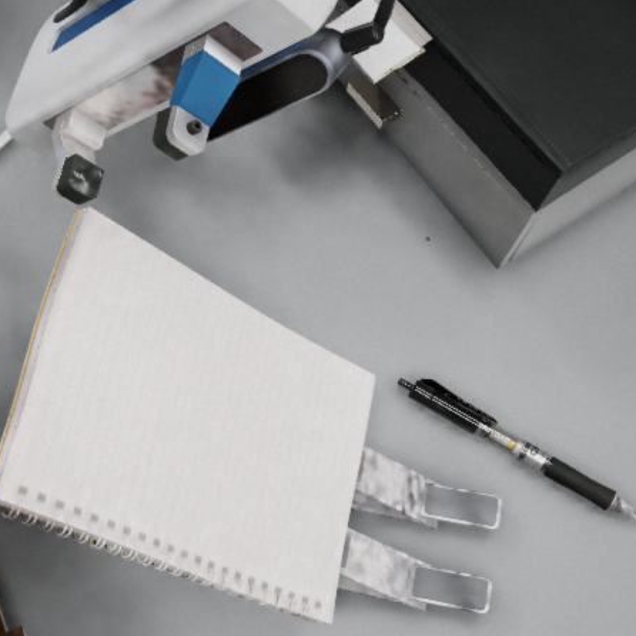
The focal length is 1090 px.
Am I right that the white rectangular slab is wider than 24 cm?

No.

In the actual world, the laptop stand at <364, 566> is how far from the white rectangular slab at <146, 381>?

16.7 cm.

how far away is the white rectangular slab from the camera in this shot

47.6 cm.

